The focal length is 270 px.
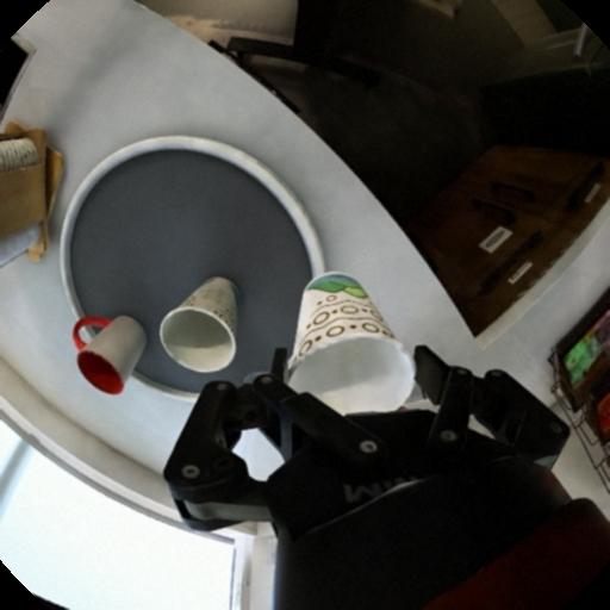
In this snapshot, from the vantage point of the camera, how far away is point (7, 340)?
1.487 feet

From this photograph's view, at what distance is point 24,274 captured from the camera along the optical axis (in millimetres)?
366

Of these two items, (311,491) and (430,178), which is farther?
(430,178)

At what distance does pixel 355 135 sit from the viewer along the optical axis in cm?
100.7

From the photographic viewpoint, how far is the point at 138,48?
0.211m

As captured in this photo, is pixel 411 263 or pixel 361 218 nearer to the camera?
pixel 361 218

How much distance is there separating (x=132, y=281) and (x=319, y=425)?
0.403 meters

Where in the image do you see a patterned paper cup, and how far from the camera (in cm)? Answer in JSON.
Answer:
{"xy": [181, 331], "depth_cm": 32.2}

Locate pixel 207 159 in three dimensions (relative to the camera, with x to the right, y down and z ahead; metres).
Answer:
(-0.119, -0.179, 0.288)

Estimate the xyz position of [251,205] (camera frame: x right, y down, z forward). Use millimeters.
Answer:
(-66, -124, 321)

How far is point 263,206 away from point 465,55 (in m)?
1.424

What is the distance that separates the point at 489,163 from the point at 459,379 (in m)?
1.188

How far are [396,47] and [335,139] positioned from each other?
0.569 metres

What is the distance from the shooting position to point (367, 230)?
0.366 m

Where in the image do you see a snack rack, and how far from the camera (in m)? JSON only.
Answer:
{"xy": [598, 306], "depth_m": 0.417}

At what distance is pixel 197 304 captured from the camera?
0.277m

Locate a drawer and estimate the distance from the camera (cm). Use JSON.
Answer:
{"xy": [539, 259], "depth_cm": 46.5}

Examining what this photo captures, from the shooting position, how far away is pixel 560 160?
522 mm

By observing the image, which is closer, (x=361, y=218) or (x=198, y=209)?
(x=198, y=209)

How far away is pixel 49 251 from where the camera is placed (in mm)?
351
